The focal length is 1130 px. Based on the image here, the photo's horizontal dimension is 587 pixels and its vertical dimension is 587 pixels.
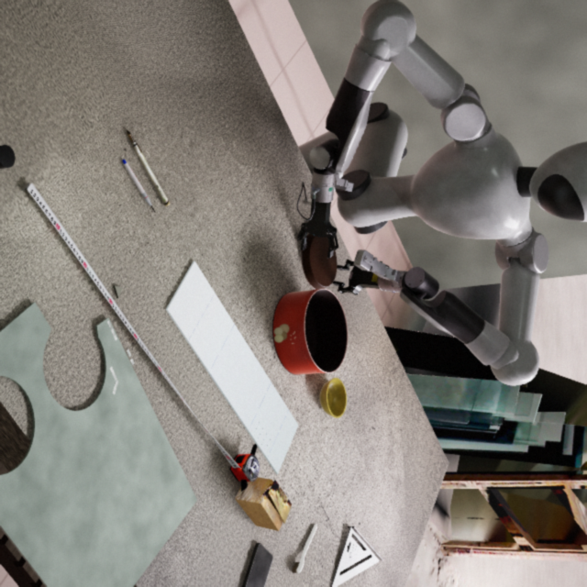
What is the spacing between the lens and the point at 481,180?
2.798 metres

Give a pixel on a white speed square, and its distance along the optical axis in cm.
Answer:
(342, 564), 293.8 cm

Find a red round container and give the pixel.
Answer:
[302, 348]

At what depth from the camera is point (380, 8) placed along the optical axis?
2602 mm

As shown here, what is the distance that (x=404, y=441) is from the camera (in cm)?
332.2

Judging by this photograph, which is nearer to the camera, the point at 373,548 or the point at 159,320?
the point at 159,320

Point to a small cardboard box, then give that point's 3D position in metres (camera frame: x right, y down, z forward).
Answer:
[268, 497], at (-0.059, 0.474, 2.634)

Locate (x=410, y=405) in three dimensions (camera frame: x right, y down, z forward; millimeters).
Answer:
(348, 334, 3374)

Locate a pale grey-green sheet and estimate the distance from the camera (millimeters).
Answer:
(87, 469), 2168 millimeters

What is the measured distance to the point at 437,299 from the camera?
289.4 centimetres

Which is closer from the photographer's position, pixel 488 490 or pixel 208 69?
pixel 208 69

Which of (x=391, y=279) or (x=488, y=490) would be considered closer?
(x=391, y=279)

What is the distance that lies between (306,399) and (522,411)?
1860 mm

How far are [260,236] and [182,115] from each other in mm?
383

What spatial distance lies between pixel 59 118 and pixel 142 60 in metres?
0.317

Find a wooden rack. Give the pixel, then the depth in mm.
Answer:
(563, 478), 4492 mm

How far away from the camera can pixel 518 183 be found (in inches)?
111.20

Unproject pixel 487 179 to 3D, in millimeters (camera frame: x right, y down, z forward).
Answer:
(478, -281, 2794)

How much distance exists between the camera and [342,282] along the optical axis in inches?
121.84

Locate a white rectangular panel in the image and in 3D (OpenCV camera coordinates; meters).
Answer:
(253,402), at (-0.094, 0.256, 2.667)

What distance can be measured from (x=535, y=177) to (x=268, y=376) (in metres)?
0.808

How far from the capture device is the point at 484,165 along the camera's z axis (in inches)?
109.81

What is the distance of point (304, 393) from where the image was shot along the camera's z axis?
287.5cm
